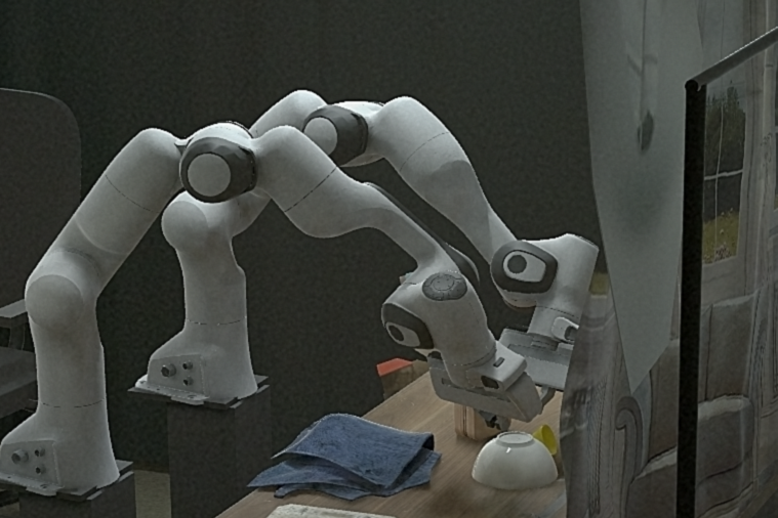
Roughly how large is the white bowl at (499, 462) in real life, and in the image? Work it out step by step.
True size ≈ 12.7 cm
Opposite edges: (475, 460), (554, 460)
Size in the image = 554 - 475 = 79 px
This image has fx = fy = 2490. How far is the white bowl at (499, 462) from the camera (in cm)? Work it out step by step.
Depth = focal length * true size / size in the image = 2490 * 12.7 / 79 = 400.3 cm
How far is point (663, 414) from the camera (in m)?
3.46
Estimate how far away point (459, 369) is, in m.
3.90
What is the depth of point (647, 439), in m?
3.44
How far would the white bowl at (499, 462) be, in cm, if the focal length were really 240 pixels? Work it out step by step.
Depth = focal length * true size / size in the image = 240 * 12.7 / 79 = 38.6 cm
